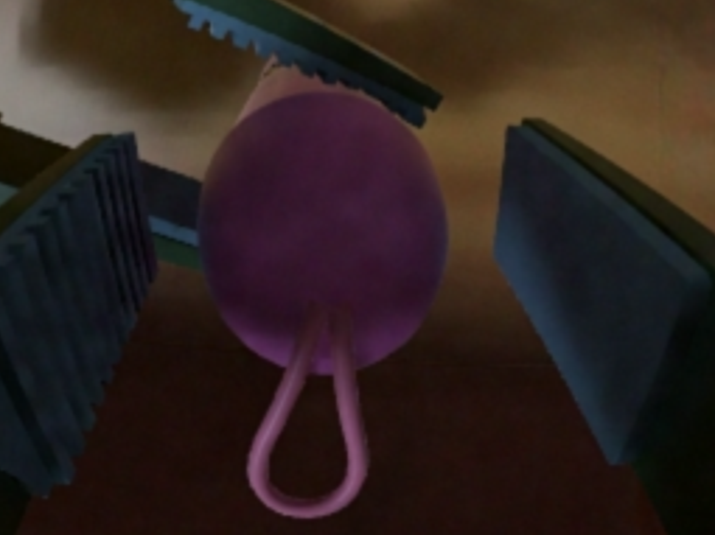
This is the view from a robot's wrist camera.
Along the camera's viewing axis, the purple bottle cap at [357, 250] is 5.5 cm out.
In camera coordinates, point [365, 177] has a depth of 5.8 cm.
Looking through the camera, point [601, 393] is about 5.2 cm away.
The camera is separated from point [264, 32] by 7.7 cm.
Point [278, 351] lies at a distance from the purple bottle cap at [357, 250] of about 1.6 cm.
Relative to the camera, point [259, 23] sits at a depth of 7.6 cm.
